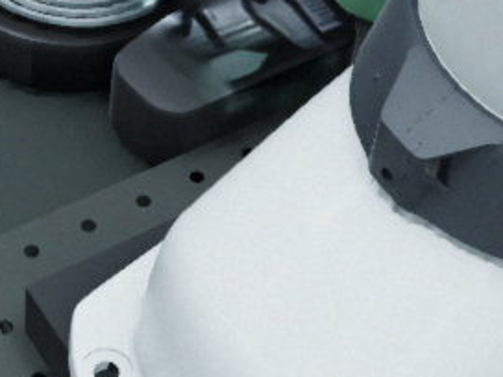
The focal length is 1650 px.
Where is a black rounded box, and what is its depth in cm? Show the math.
Position in the image: (154, 108)
Opposite edges: (109, 113), (345, 9)
Apparent size = sqrt((345 - 109)**2 + (113 - 9)**2) = 258 px
Actual size ~ 11.1 cm
Distance = focal length * actual size / apparent size = 1650 * 11.1 / 258 = 71.0 cm
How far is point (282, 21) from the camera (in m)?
0.70
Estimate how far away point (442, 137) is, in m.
0.45
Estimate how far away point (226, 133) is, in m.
0.68
